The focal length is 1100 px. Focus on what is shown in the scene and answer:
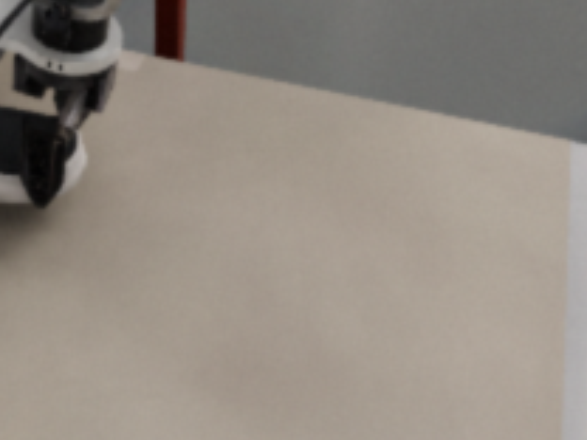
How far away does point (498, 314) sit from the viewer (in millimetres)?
745

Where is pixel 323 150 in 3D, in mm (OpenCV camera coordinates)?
(22, -52, 859)

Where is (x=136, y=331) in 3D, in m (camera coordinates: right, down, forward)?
(-0.101, 0.072, 0.701)

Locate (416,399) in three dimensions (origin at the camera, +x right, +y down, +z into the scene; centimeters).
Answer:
(7.5, 11.1, 68.3)

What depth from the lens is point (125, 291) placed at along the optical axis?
0.726 m

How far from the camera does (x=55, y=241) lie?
0.755m

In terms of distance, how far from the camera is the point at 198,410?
65.8cm

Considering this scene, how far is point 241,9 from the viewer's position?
2.470m

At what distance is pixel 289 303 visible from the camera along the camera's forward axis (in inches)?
28.88

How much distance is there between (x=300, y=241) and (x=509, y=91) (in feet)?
5.348

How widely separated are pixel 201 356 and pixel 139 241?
0.114 meters

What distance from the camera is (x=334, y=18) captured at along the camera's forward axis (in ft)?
8.129

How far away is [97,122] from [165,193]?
9.8 cm

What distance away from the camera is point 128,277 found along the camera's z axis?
28.98 inches

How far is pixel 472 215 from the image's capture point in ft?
2.685
